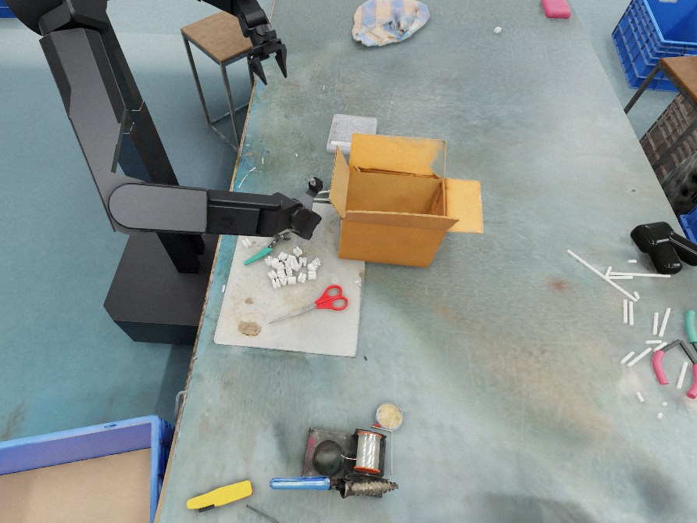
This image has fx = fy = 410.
Work out whether the cardboard box at (408, 218) or the blue handled soldering iron at (286, 484) is the more distant one.
the cardboard box
Need the camera-distance difference: pixel (541, 275) minus the black soldering iron stand at (323, 449). (Unit: cm)
approx. 27.3 centimetres
Is it pixel (34, 446) or the plaid cloth at (394, 16) that's closer to the camera?
pixel (34, 446)
Work out how far pixel (237, 451) is from the camera's viewpoint. (Unit: cm)
approx. 78.9 centimetres
